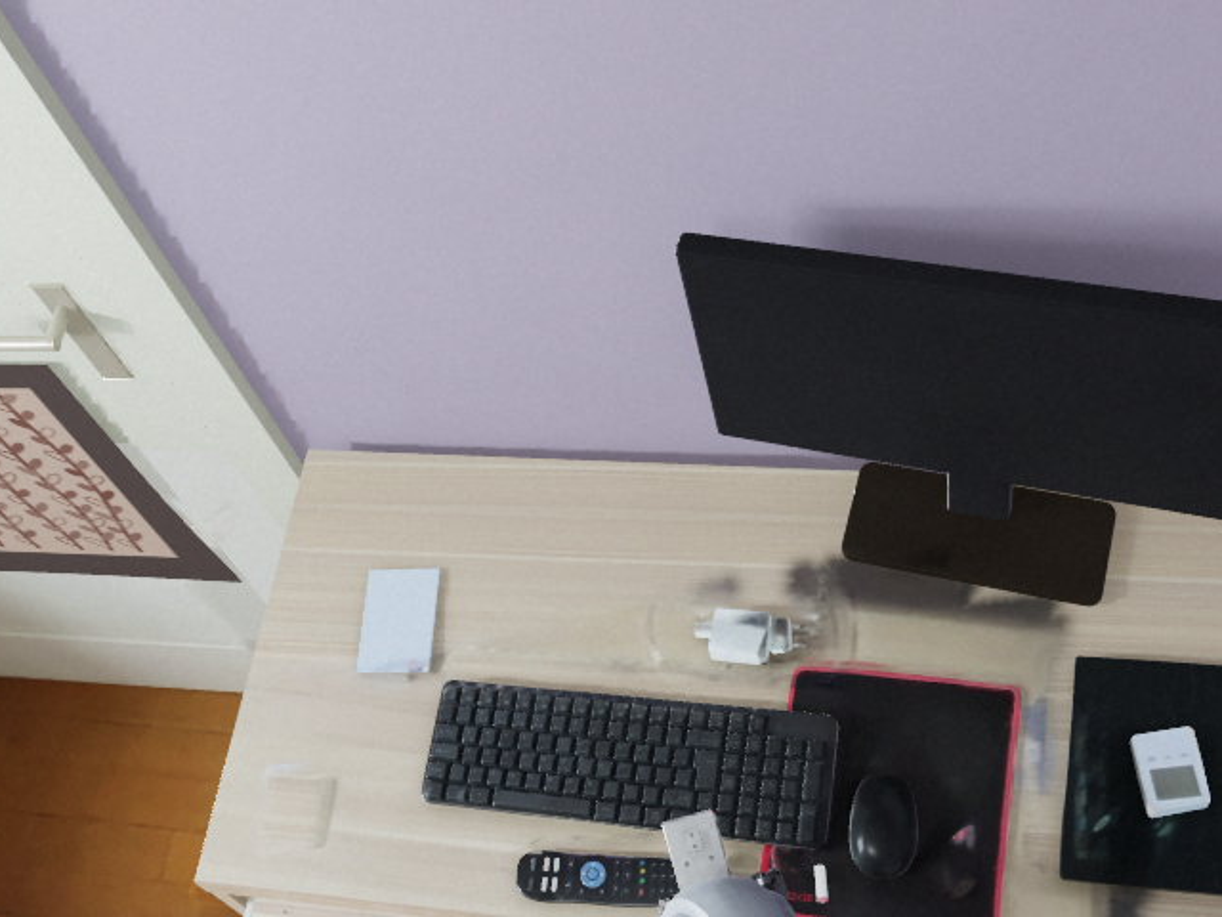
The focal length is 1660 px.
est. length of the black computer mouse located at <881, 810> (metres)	0.1
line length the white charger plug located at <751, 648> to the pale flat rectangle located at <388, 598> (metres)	0.4
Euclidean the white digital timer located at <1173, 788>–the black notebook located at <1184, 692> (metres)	0.1
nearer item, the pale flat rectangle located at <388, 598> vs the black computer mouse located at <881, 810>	black computer mouse
